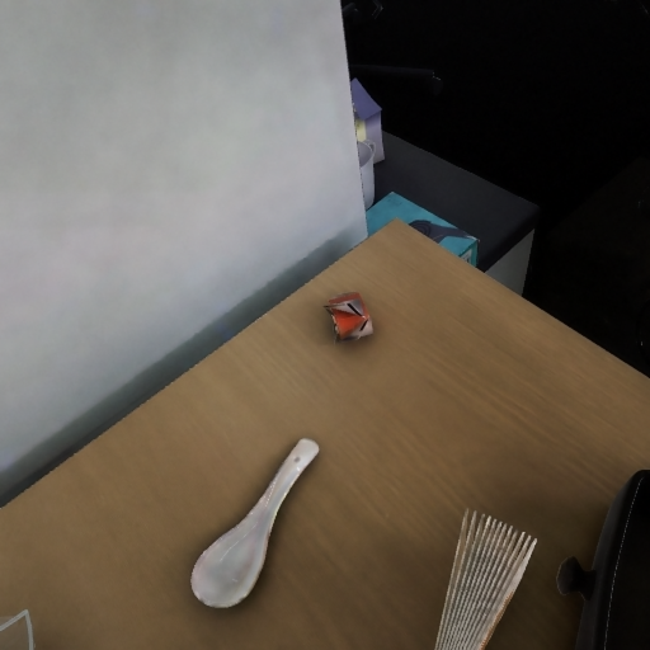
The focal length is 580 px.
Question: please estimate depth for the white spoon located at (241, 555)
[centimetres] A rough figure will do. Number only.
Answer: 42

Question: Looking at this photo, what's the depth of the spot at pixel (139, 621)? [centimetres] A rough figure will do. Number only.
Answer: 41

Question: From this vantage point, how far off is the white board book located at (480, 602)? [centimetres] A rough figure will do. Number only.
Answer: 29

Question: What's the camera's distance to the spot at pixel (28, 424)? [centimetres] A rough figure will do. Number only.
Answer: 55

